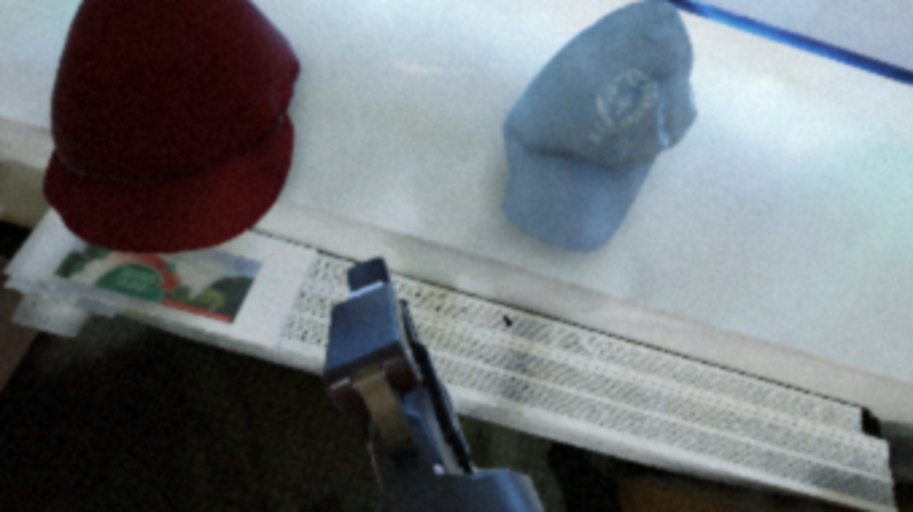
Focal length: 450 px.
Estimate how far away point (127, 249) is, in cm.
34.9
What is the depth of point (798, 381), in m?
0.566
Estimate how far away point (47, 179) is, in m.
0.359
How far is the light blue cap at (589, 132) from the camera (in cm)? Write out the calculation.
Physical size: about 23.1 cm
Edge pixels: (520, 228), (678, 11)
Size in the image = sqrt((678 - 520)^2 + (228 - 11)^2) = 268 px
Depth = focal length * physical size / size in the image = 450 * 23.1 / 268 = 38.8 cm
